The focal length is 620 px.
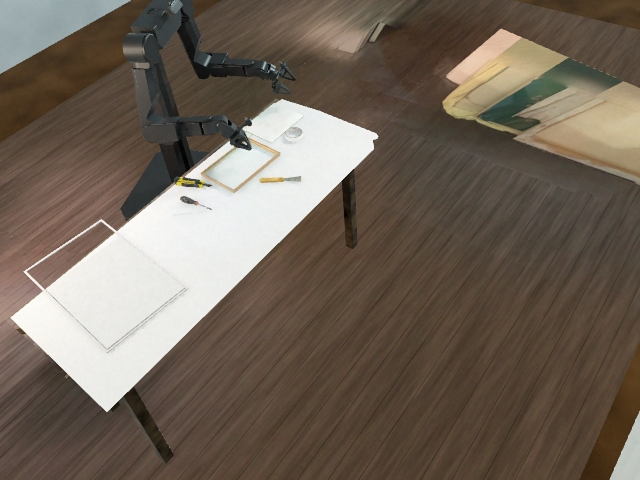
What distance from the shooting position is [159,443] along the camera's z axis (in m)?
2.55

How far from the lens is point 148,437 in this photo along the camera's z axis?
248.9 centimetres

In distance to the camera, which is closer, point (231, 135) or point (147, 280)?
point (147, 280)

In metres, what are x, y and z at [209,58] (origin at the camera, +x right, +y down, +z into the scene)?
(-0.564, -0.927, 3.157)

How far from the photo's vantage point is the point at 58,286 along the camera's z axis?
2.45m

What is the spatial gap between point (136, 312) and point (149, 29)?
1.21 m

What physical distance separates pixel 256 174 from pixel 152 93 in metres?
0.57

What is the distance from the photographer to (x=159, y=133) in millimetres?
2761

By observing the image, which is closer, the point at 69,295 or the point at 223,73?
the point at 69,295

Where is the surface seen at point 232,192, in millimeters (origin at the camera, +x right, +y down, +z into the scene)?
(-390, -212, 2758)

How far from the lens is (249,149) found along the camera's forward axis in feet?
9.32

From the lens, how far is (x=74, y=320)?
7.652 feet

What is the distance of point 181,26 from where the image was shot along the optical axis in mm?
2942

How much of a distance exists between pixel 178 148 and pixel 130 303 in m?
1.16

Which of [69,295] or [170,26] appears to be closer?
[69,295]

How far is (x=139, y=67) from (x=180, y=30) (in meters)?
0.43

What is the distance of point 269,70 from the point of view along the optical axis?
121.65 inches
